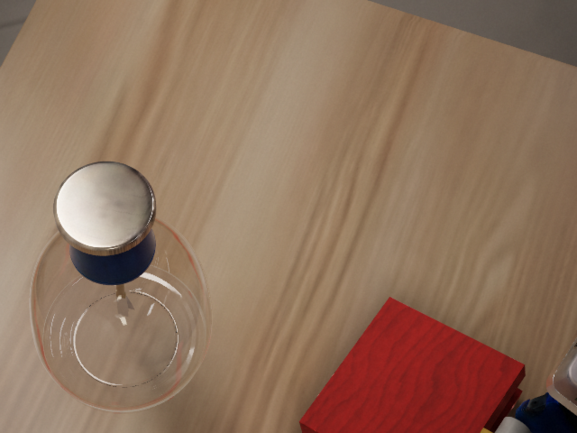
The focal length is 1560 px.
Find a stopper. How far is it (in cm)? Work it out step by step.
Position in the image: (112, 210)
Opposite edges: (104, 161), (104, 284)
Span in pixels = 284 − 161 = 123 px
True span ≈ 6.1 cm
Distance = focal length × true span / span in pixels = 1560 × 6.1 / 123 = 77.4 cm
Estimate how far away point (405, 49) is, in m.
0.953
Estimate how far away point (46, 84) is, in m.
0.930
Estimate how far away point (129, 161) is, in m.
0.908
